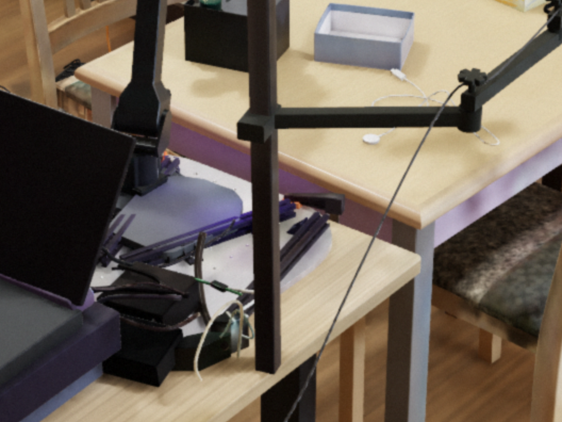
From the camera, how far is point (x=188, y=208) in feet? 10.9 ft
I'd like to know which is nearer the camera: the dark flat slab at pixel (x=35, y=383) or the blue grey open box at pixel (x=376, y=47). the dark flat slab
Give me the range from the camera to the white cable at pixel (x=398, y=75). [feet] 12.1 ft
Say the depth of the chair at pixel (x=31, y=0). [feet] 13.9 ft
